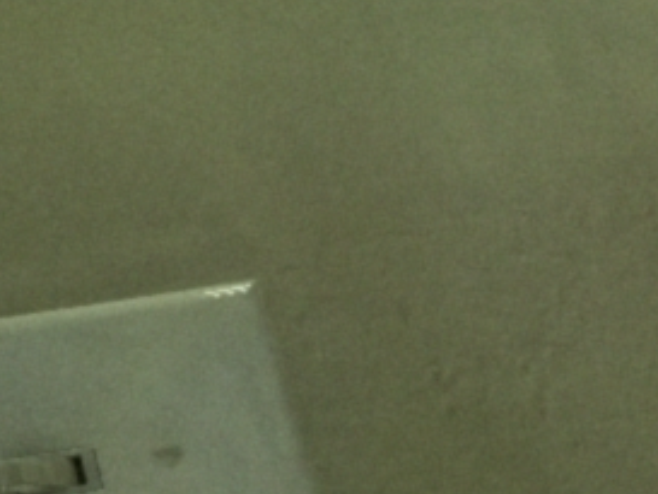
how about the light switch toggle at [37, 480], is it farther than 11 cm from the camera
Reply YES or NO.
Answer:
YES
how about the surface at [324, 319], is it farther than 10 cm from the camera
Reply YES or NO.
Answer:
YES
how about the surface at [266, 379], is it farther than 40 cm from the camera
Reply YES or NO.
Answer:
NO
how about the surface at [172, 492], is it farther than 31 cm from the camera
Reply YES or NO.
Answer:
NO
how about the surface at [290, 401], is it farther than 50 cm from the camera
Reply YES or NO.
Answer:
NO
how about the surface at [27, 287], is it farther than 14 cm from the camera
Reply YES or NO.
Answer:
YES
